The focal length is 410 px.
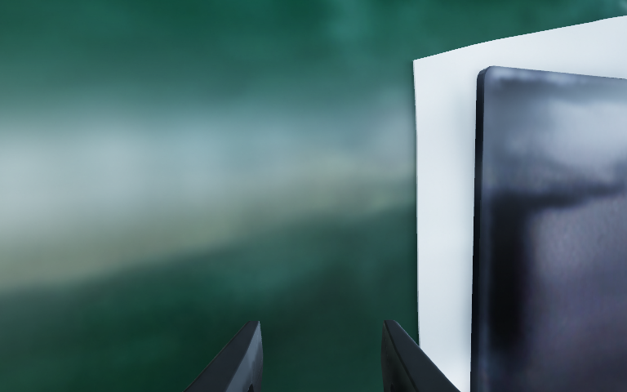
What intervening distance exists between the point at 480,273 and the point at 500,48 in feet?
0.380

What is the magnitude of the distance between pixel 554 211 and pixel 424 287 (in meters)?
0.089

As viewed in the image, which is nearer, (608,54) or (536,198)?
(536,198)

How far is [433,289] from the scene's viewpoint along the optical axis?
20.1 centimetres

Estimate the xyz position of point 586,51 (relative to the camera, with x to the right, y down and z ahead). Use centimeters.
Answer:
(15.8, -8.4, 24.0)

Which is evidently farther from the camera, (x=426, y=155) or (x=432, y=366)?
(x=426, y=155)

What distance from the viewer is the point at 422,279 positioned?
19.8 cm

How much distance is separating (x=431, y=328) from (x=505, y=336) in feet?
0.142

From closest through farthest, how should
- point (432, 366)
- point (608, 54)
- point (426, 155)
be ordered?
point (432, 366) → point (426, 155) → point (608, 54)

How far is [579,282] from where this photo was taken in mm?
233

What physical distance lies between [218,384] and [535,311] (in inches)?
7.92

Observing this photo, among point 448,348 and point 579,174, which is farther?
point 579,174

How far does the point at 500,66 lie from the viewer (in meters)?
0.208

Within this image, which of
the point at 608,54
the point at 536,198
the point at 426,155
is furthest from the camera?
the point at 608,54

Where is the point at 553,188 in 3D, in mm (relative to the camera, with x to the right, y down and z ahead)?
(129, -4, 224)

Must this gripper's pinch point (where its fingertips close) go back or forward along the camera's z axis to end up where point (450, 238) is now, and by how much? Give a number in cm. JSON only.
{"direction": "forward", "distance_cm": 9.6}

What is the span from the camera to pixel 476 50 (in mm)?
209

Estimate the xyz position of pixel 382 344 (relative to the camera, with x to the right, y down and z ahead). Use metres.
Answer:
(0.018, 0.038, 0.106)

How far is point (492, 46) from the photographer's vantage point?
213 mm

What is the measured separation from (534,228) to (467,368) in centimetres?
8.1

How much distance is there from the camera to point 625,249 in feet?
0.816

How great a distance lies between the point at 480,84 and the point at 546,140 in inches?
2.02

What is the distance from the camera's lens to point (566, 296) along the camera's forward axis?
0.752 feet

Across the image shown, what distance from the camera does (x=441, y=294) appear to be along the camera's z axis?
0.666 ft

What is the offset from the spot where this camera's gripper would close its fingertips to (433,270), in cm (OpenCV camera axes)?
(5.6, -0.1, 9.2)

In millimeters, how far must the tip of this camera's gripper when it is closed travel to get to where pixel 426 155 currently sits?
118

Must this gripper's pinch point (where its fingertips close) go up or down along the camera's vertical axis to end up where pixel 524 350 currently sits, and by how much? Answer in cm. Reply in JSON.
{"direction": "down", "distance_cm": 4.4}
